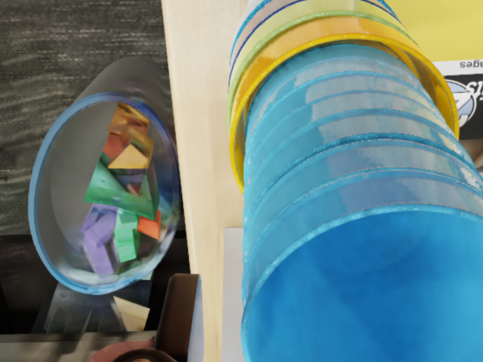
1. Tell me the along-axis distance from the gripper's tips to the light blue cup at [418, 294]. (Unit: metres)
0.037 metres
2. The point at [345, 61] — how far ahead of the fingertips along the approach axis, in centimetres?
7.4 centimetres
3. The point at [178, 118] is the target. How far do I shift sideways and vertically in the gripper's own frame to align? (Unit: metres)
left by 0.081 metres / down by 0.024 metres
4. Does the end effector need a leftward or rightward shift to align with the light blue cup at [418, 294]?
right
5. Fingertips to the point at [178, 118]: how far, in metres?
0.350 metres
